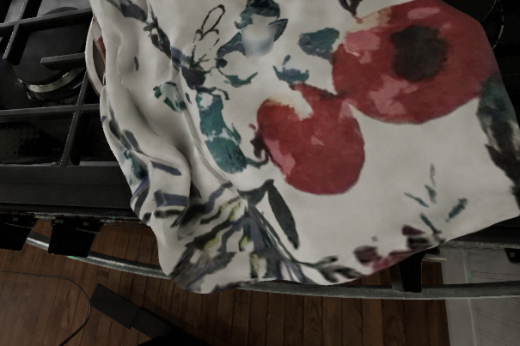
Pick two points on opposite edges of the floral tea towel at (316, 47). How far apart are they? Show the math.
True size ≈ 17.4 cm
Endpoints: (102, 126), (445, 1)
Apparent size = √((445 − 102)² + (126 − 1)²) = 365 px
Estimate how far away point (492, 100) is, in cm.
11.4
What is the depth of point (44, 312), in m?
1.225
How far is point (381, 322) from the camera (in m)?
0.910
